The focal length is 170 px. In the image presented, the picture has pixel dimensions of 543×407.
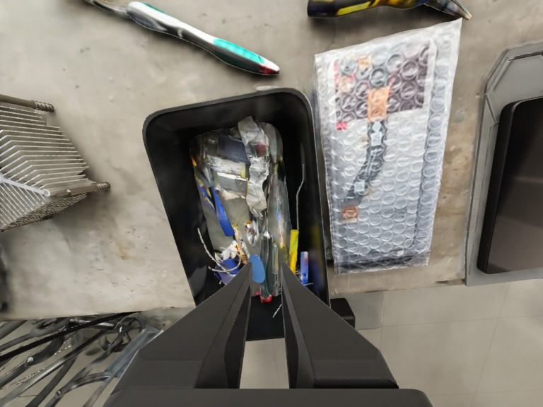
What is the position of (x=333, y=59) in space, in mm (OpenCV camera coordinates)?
(42, -97, 115)

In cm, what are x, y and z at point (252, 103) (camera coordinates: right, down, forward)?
(-1.2, -6.3, 10.8)

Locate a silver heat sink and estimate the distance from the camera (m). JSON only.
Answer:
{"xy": [44, 170], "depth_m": 0.127}

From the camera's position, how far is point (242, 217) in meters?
0.17

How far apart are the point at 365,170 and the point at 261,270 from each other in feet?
0.42

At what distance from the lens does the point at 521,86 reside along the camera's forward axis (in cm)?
13.8

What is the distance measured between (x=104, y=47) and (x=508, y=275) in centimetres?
44.3

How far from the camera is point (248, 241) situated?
17.4 centimetres

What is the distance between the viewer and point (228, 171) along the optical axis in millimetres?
156

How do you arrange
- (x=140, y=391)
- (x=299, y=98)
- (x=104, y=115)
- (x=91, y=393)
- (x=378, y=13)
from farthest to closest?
(x=91, y=393), (x=104, y=115), (x=378, y=13), (x=299, y=98), (x=140, y=391)

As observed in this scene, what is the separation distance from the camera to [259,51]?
137 millimetres

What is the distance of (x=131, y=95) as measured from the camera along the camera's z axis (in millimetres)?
146

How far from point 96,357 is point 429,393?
204.4 centimetres

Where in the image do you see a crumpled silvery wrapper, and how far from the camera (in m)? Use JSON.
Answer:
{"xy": [261, 151], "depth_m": 0.133}

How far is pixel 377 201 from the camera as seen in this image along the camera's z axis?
146mm

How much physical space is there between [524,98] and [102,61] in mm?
346

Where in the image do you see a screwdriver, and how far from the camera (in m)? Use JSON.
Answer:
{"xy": [266, 260], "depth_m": 0.165}

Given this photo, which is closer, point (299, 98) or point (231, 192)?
point (299, 98)

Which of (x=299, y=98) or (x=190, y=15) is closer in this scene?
(x=299, y=98)

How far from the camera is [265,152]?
13.4 centimetres
